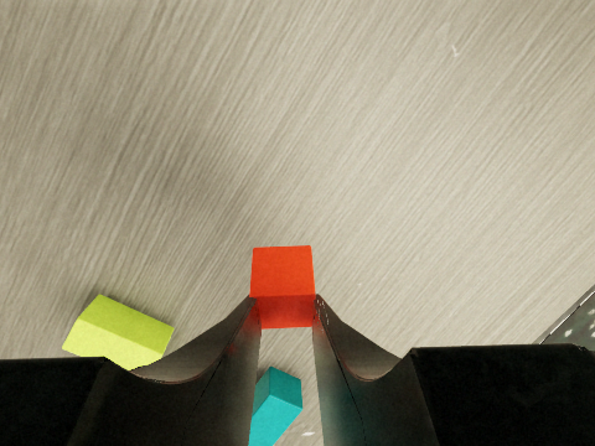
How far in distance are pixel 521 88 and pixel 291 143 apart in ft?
0.424

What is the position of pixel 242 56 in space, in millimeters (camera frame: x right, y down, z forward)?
(-28, -84, 174)

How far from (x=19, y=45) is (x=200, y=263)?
0.140 meters

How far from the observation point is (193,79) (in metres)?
0.177

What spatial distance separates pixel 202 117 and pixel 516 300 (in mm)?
236

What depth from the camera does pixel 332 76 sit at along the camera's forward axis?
0.180 m

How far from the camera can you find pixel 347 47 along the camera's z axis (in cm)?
17.5

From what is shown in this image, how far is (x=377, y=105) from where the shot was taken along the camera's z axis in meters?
0.186

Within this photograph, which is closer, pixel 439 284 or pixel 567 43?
pixel 567 43

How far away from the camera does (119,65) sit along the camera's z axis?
0.173m

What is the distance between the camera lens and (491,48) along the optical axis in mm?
179

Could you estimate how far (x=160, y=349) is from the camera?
8.11 inches

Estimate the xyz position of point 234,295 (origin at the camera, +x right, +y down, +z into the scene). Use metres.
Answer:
(-0.040, 0.047, 0.223)

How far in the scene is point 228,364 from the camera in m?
0.085

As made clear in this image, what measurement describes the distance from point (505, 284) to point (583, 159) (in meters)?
0.090

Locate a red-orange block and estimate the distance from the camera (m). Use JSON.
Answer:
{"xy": [280, 268], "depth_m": 0.140}

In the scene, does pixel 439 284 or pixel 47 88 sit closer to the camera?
pixel 47 88
